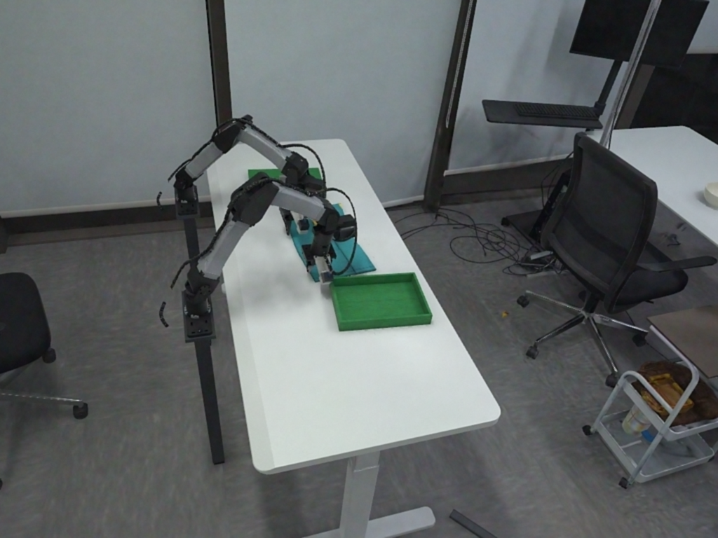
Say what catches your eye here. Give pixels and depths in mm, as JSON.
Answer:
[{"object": "box", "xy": [393, 305], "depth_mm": 1720}]

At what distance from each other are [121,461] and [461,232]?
7.486 feet

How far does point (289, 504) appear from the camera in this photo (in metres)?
1.983

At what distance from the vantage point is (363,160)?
125.41 inches

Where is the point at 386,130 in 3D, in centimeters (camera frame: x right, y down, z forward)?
(15.9, -79.6, 312.5)

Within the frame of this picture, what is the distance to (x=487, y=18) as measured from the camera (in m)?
2.783

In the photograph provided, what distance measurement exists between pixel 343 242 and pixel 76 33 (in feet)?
5.236

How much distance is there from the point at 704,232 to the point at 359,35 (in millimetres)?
1810

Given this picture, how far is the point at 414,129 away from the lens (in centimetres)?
319.7

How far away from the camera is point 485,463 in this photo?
7.157 ft

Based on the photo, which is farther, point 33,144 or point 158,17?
point 33,144

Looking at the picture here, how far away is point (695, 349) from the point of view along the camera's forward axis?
5.938 ft

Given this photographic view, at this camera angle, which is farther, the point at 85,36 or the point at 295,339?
the point at 85,36

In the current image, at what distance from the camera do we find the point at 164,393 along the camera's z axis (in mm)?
2314

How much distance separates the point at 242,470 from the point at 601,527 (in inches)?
53.45

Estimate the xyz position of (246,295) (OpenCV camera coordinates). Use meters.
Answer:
(-0.352, 0.085, 1.703)

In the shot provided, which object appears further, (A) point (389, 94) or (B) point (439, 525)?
(A) point (389, 94)

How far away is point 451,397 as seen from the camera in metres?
1.461
